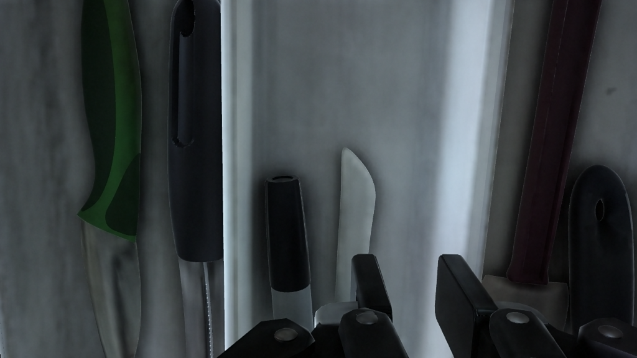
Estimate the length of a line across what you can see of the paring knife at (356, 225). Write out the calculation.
Actual size ≈ 1.5 cm
Edges: (339, 224), (371, 226)
Size in the image = √((371 − 339)² + (226 − 224)²) = 32 px
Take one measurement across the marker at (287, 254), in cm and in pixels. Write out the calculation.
Actual size ≈ 1.8 cm
Edges: (268, 256), (308, 252)
Size in the image = √((308 − 268)² + (256 − 252)²) = 40 px
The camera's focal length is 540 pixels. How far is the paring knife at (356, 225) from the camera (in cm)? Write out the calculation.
Distance from the camera = focal length × actual size ÷ size in the image = 540 × 1.5 ÷ 32 = 25.3 cm
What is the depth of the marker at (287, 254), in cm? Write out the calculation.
Distance from the camera = focal length × actual size ÷ size in the image = 540 × 1.8 ÷ 40 = 24.3 cm
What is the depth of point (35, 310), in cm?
23.4
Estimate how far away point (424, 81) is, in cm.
23.7
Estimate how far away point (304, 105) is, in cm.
23.8
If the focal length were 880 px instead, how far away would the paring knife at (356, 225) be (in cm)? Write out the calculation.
Distance from the camera = focal length × actual size ÷ size in the image = 880 × 1.5 ÷ 32 = 41.2 cm
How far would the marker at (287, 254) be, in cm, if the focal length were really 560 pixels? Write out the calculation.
Distance from the camera = focal length × actual size ÷ size in the image = 560 × 1.8 ÷ 40 = 25.2 cm
